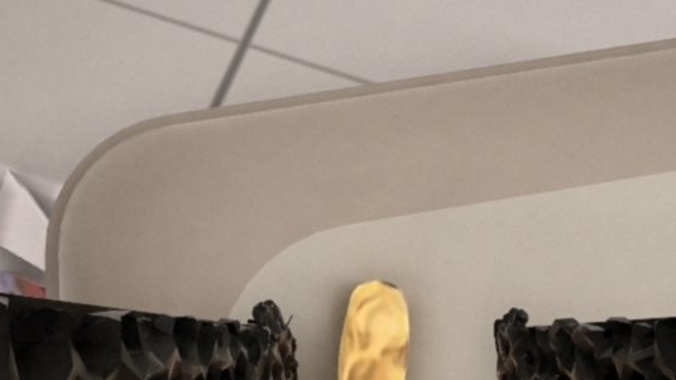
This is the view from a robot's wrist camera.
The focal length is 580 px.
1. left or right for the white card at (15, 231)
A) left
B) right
A) left
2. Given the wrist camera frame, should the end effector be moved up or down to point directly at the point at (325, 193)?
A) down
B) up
B) up
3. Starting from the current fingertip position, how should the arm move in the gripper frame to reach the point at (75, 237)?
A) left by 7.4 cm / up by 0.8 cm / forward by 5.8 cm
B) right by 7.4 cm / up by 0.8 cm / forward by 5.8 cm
A) left by 7.4 cm / up by 0.8 cm / forward by 5.8 cm
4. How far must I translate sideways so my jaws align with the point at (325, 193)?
left by 1.2 cm
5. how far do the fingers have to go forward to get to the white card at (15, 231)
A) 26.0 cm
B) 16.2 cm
B) 16.2 cm
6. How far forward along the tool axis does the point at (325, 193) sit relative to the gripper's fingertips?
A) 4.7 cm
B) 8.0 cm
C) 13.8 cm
A) 4.7 cm
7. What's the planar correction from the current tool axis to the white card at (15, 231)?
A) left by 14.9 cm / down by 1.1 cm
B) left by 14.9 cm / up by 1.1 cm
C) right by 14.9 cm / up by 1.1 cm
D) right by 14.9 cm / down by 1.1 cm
A) left by 14.9 cm / down by 1.1 cm
